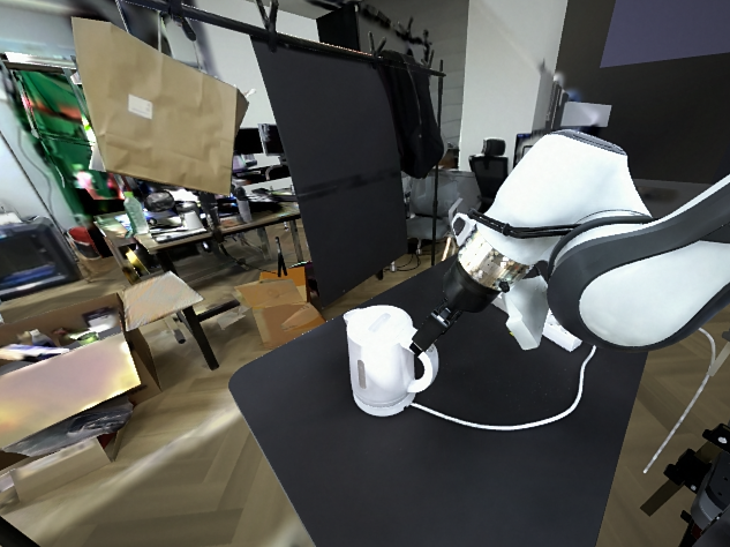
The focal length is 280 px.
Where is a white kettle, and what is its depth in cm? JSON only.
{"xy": [377, 347], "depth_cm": 47.3}
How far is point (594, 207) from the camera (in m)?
0.27
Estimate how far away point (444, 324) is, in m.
0.36
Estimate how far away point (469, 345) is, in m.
0.72
